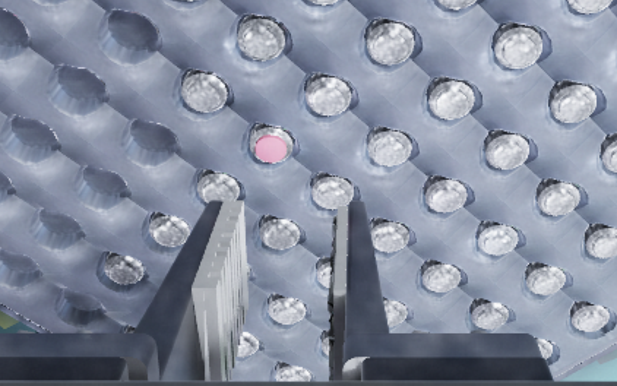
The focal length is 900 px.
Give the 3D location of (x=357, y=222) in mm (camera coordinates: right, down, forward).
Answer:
(9, 6, 170)

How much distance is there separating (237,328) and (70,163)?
0.063m

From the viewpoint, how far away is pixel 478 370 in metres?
0.110

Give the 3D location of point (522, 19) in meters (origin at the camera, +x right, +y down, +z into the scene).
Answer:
(0.043, -0.035, 0.178)

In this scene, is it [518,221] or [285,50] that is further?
[518,221]

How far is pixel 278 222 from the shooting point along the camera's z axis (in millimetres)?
216

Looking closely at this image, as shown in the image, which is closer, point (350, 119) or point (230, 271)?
point (230, 271)

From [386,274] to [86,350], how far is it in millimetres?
117

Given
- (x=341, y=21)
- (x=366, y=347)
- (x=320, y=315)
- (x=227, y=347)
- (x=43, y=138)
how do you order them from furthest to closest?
(x=320, y=315)
(x=43, y=138)
(x=341, y=21)
(x=227, y=347)
(x=366, y=347)

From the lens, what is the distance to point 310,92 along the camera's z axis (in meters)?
0.192

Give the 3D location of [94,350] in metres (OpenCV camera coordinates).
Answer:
(-0.027, 0.020, 0.117)

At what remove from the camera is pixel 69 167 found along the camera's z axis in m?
0.210

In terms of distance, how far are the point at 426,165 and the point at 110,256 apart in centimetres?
8.2

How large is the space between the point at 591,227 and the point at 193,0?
109 mm

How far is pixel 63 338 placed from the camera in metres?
0.120

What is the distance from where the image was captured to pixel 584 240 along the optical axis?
22.0 centimetres

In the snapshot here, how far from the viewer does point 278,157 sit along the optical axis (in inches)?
7.93

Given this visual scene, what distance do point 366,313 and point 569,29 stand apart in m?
0.079

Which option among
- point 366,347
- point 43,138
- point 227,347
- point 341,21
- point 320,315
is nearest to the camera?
point 366,347

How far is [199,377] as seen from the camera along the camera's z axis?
152 millimetres

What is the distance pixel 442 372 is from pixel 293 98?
0.095m

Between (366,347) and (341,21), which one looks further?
(341,21)

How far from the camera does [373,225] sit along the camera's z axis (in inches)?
8.55
